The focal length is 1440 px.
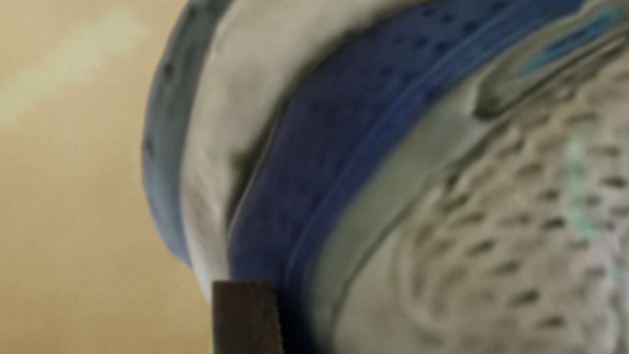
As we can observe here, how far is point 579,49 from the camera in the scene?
160 millimetres

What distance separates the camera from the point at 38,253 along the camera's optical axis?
0.45 metres

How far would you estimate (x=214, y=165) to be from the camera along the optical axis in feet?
0.63

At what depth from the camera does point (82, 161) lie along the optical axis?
1.431 ft

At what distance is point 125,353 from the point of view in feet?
1.56

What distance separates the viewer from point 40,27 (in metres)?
0.41

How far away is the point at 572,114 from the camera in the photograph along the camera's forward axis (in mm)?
153

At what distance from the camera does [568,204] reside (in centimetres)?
14.7

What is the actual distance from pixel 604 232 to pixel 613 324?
1.1 centimetres

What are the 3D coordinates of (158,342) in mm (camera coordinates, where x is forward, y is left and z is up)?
(476, 52, -55)

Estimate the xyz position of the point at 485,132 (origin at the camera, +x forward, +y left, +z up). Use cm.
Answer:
(15.3, -1.8, 0.5)

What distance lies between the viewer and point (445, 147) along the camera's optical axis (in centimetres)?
15.6

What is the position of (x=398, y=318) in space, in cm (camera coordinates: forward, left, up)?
(14.3, -0.8, -1.4)
